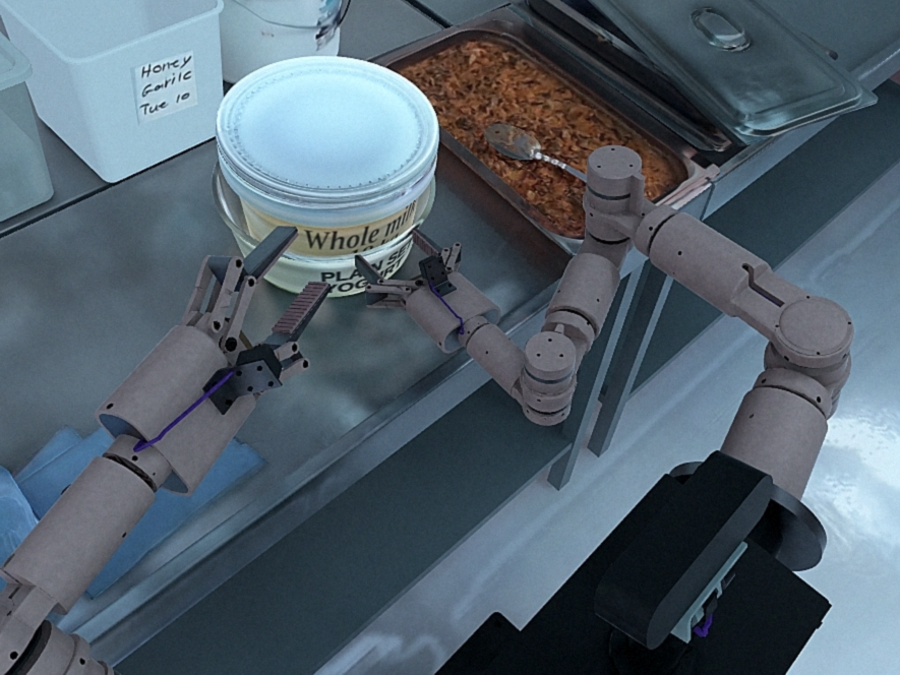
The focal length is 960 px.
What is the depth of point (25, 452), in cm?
111.9
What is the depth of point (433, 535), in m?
1.876
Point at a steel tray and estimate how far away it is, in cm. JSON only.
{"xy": [676, 121], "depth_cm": 161.2}
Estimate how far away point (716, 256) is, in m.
1.064
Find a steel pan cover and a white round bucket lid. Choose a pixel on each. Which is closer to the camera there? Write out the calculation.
Steel pan cover: pixel (684, 26), depth: about 166.1 cm
White round bucket lid: pixel (347, 112), depth: about 127.5 cm
Compare the depths: 127.5 < 166.1
Answer: white round bucket lid
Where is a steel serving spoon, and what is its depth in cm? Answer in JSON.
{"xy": [525, 151], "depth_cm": 153.1}
